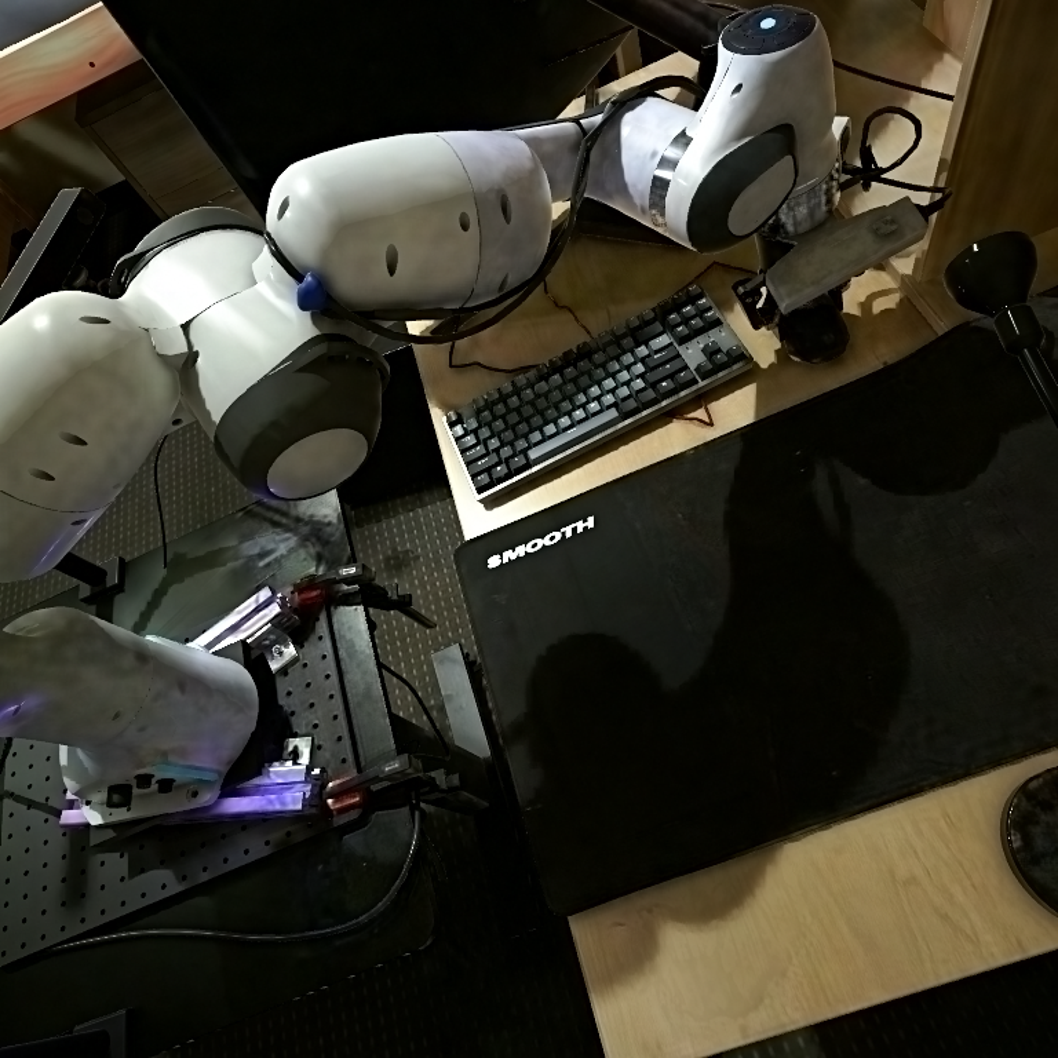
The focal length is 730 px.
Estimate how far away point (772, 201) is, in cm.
59.2
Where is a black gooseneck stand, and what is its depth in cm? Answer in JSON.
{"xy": [1006, 274], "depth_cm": 28.2}
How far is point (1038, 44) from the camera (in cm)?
60.1
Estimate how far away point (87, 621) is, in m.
0.624
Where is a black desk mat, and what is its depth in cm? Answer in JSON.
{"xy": [706, 679], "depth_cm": 70.1}
